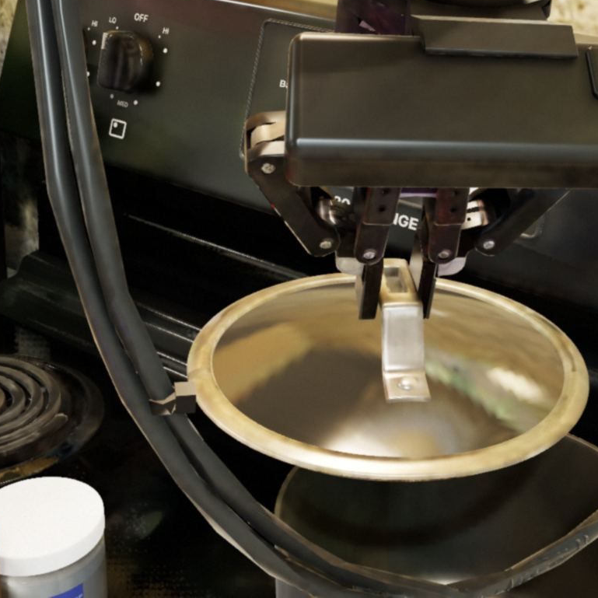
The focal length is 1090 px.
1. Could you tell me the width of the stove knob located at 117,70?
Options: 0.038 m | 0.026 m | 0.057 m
0.038 m
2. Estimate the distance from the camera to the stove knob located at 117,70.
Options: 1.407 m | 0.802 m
0.802 m
